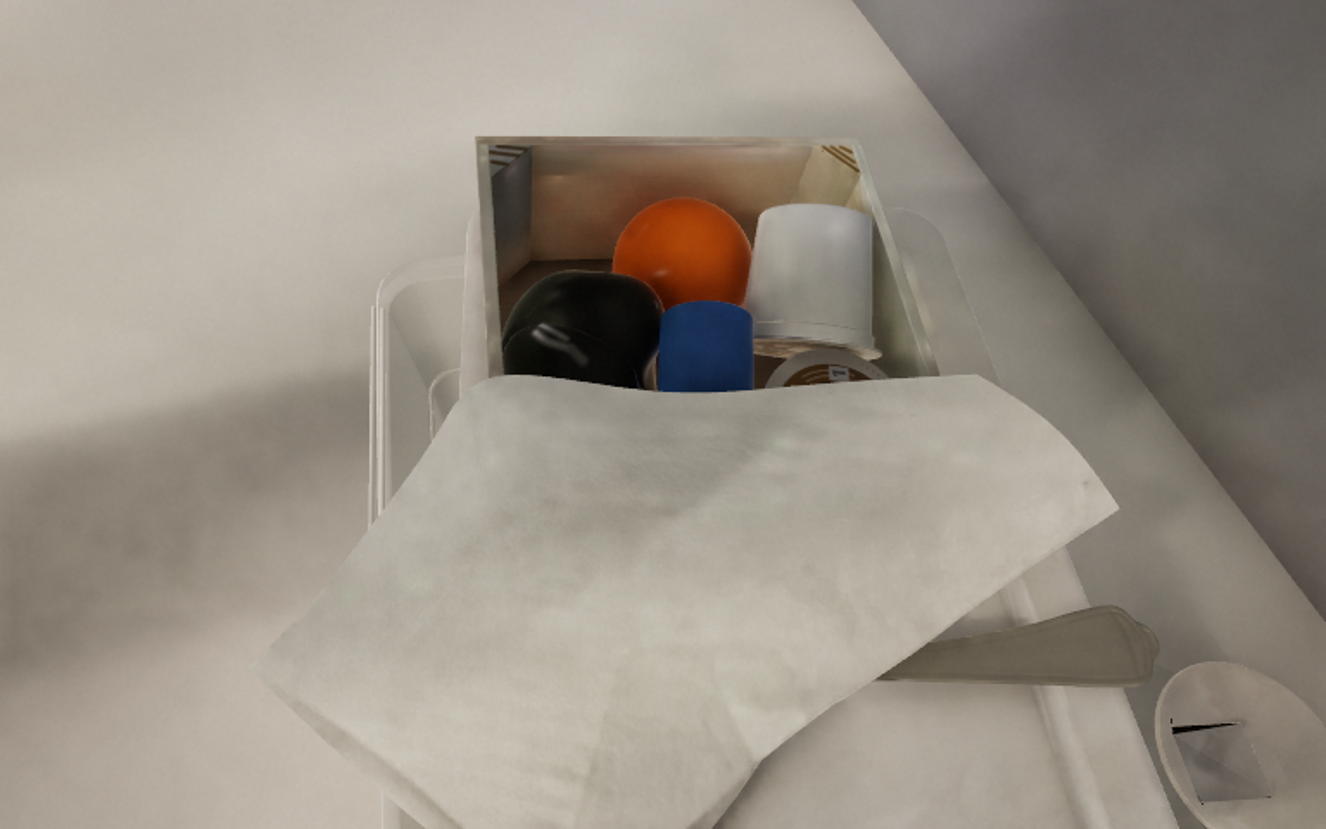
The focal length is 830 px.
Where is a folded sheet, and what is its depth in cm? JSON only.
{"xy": [544, 569], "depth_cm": 20.4}
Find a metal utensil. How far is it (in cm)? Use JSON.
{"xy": [1128, 653], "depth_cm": 25.2}
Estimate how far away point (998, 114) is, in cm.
55.1
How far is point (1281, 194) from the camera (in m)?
0.39
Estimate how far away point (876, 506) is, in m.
0.21
